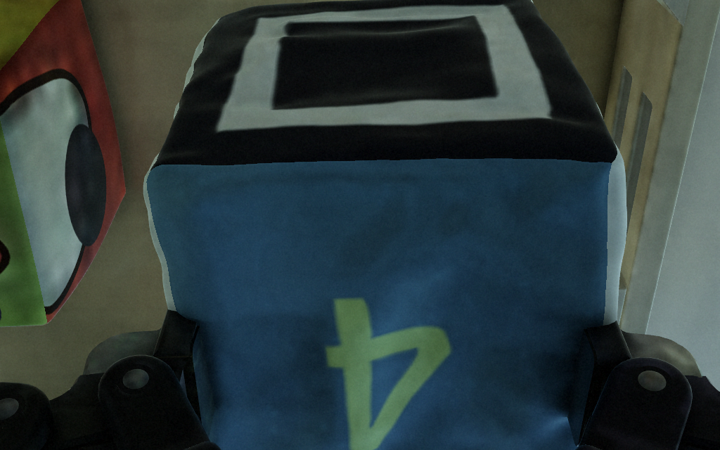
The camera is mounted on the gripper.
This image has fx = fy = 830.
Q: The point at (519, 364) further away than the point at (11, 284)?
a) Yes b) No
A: b)
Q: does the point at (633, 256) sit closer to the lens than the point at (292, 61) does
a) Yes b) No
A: b)
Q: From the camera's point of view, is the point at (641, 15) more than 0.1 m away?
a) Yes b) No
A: a)
